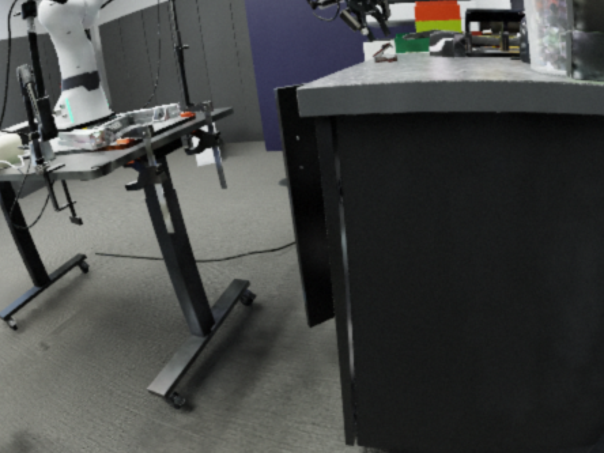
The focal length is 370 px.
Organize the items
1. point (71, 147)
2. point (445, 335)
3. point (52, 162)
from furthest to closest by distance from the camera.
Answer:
point (71, 147) → point (52, 162) → point (445, 335)

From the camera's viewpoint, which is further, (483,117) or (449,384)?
(449,384)

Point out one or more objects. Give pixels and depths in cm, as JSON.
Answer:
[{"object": "red toy brick", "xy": [441, 7], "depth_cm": 122.4}]

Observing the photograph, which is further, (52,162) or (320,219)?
(320,219)

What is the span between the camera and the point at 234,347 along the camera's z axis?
48.92 inches

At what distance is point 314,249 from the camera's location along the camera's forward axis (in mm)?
1049

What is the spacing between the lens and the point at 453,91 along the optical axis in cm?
36.3

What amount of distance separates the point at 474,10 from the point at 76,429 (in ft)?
5.53

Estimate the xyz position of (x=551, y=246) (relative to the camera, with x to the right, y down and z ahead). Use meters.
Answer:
(0.333, 0.034, 0.421)

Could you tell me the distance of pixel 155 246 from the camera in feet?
6.53

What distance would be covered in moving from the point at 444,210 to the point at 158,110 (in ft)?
2.83

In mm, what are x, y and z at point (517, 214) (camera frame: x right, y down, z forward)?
(273, -10, 418)

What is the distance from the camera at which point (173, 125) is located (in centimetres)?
90.9

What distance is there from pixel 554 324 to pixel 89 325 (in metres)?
1.61

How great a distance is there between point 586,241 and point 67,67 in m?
1.22

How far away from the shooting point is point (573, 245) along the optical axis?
0.41m

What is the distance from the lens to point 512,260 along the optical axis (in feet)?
1.47

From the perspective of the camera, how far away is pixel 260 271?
1667 millimetres
